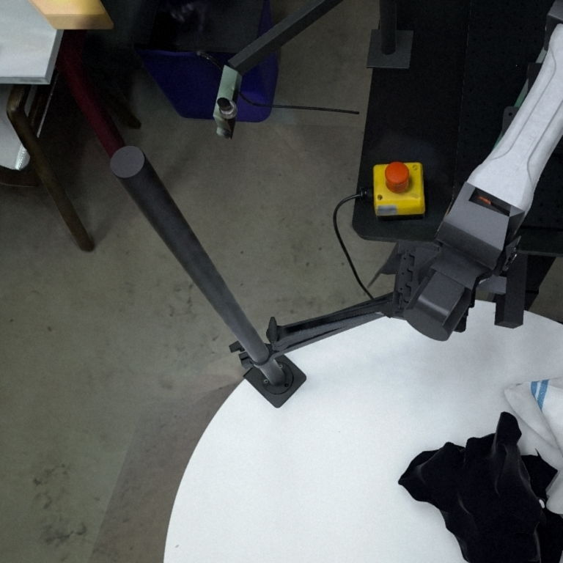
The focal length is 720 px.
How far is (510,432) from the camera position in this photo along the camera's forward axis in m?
1.024

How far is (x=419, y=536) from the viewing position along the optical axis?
44.23 inches

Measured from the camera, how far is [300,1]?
2349 mm

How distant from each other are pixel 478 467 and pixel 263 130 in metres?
1.439

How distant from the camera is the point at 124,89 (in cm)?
233.6

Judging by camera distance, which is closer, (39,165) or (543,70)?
(543,70)

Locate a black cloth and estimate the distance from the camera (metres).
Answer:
(507, 492), 0.980 metres

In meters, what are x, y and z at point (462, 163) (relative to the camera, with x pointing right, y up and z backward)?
(0.299, 0.195, -1.182)

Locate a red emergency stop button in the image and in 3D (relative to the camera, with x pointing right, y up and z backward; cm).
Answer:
[399,172], at (18.0, 16.6, -109.3)

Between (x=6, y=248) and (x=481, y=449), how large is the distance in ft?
5.441

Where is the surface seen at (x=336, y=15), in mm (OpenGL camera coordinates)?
(176, 858, -2312)

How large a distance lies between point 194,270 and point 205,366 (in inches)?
52.68

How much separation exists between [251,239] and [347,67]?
0.636 meters

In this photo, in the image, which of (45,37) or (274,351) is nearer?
(274,351)

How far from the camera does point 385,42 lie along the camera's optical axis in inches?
49.08

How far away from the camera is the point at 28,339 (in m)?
2.098

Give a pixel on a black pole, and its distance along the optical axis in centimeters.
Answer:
[153,200], 55.0 centimeters

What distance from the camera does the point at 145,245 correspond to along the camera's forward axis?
2.142m

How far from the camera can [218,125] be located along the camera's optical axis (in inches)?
40.96

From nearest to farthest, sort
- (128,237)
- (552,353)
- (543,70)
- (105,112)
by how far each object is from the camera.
(543,70)
(552,353)
(105,112)
(128,237)
